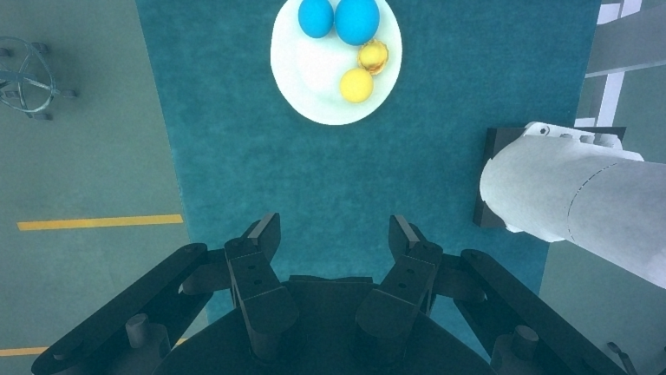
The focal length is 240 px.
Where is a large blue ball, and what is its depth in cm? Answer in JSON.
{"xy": [352, 28], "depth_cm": 31.0}
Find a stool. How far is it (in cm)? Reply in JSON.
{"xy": [12, 74], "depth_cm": 91.1}
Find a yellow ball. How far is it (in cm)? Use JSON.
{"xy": [354, 85], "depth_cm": 33.3}
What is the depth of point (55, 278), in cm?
131.6
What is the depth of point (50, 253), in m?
1.27
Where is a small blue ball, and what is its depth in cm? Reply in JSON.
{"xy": [317, 23], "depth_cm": 31.5}
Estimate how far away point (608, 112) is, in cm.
90.9
